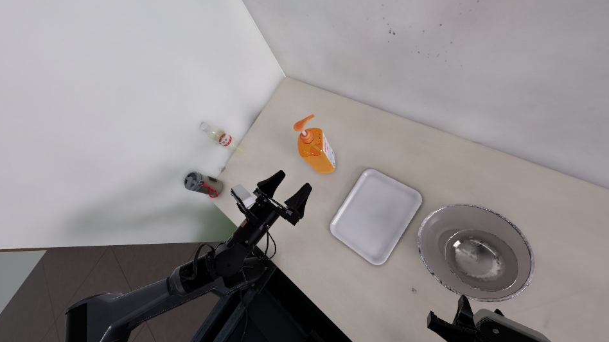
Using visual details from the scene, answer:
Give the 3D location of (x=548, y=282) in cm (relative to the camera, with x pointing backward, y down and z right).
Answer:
(-46.7, 26.4, 57.0)

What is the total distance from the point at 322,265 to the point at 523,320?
48.7 cm

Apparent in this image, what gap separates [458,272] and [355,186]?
1.123ft

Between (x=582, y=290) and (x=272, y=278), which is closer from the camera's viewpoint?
(x=582, y=290)

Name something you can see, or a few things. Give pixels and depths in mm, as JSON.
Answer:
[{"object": "water bottle", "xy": [220, 138], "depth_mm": 765}, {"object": "orange soap bottle", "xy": [312, 155], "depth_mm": 559}, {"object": "small shiny bowl", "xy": [472, 248], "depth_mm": 512}, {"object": "flask", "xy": [198, 186], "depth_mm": 761}, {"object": "white tray", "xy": [374, 197], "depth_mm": 648}]

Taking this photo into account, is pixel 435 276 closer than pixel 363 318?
Yes

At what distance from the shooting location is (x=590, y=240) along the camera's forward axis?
467mm

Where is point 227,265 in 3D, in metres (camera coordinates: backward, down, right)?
(-0.385, 0.193, -0.156)

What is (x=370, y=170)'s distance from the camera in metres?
0.670

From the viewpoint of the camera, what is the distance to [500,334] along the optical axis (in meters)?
0.248

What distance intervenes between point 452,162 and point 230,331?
3.006ft

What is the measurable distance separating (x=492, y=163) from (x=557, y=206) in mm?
162

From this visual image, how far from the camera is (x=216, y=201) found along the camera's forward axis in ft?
2.848

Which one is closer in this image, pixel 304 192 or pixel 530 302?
pixel 304 192

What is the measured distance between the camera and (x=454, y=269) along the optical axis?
500mm

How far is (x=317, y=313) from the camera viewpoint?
0.628 metres

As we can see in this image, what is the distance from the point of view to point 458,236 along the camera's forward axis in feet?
1.704

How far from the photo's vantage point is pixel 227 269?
384mm
